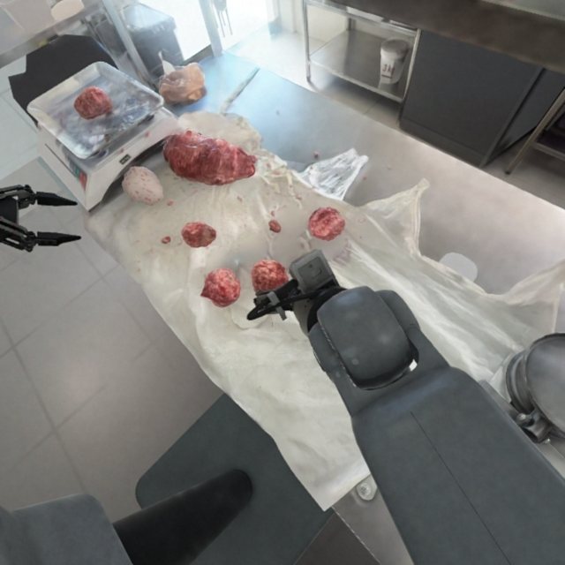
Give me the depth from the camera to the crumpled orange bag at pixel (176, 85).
Depth: 91.6 centimeters.

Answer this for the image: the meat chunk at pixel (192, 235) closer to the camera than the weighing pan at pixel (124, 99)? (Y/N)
Y

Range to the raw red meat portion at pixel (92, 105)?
Estimated at 73.7 centimeters.

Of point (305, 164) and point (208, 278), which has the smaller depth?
Point (208, 278) is closer.

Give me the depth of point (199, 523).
Close to 60.5 centimeters.

